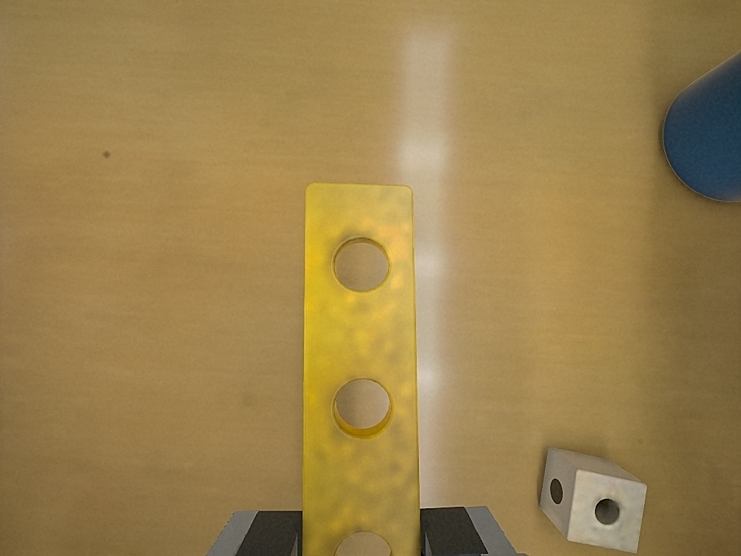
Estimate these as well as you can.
**Question:** sideways offset the white block vs gripper
Give it in m. Just the number. Positive means right.
**Answer:** +0.095

**Question:** tcp to the white block along the approach axis, how far
Give it in m. Just the number.
**Answer:** 0.075

